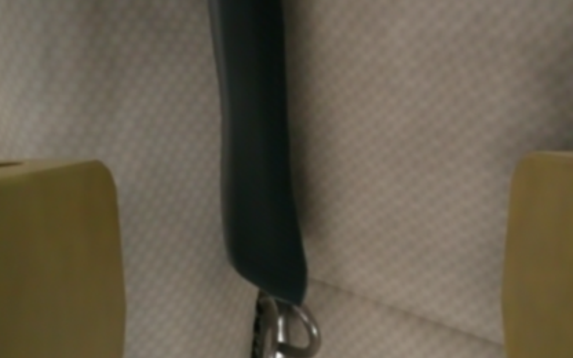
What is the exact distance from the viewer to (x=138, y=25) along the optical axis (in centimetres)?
8.6

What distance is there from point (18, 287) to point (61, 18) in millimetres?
34

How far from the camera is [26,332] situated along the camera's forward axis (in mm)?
56

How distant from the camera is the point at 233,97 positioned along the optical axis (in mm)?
89

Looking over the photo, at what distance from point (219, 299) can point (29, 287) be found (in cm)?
5.0

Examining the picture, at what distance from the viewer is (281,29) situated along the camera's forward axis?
2.99 inches

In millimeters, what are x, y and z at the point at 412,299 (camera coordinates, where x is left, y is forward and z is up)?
(-11, 103, -11)

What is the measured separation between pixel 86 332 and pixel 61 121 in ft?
0.08

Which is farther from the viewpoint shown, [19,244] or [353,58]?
[353,58]

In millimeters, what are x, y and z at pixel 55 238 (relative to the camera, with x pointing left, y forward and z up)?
(12, 61, -3)

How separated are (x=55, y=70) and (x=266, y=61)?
0.67 inches

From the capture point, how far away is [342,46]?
3.34 inches

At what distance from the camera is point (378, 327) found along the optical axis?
0.350 ft

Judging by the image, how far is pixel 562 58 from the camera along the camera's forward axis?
78mm

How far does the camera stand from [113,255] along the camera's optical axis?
0.08 metres

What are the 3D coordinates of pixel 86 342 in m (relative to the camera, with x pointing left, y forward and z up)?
(0.012, 0.069, -0.010)

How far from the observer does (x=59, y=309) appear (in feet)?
0.20

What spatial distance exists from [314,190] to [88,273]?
1.35 inches

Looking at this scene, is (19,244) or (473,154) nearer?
(19,244)

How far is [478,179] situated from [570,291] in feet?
0.09
